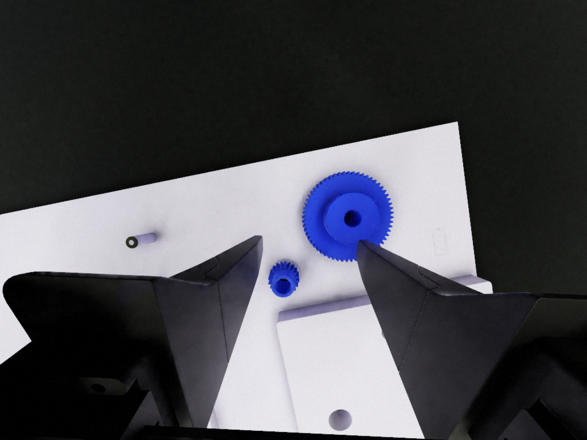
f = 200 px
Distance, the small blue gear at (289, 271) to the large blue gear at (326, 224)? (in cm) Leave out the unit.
4.2
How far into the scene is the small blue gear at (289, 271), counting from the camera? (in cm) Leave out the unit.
13.6
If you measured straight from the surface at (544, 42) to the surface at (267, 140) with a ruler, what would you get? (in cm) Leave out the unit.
21.1
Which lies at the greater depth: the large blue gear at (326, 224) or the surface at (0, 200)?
surface at (0, 200)
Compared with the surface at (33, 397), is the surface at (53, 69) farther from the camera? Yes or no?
yes
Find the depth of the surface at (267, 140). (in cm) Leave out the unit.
14.6
